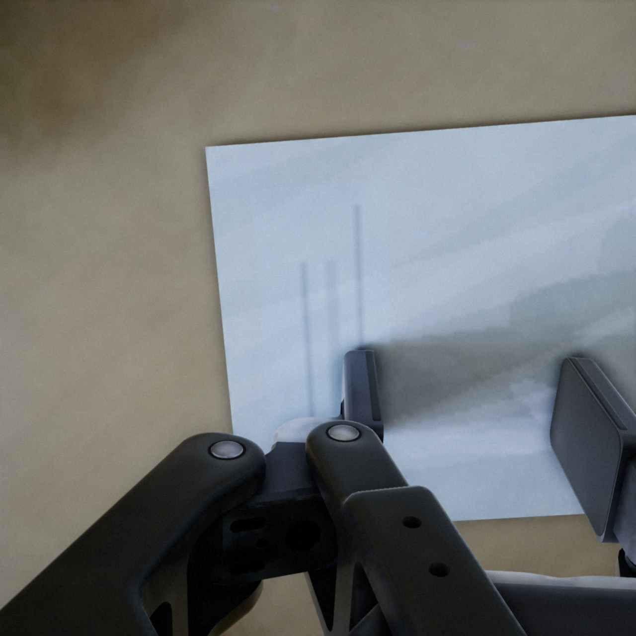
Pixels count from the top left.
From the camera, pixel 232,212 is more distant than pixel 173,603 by 5.6 cm.
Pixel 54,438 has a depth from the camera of 17.6 cm.
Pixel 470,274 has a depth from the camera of 15.9 cm.
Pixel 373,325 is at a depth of 16.3 cm.
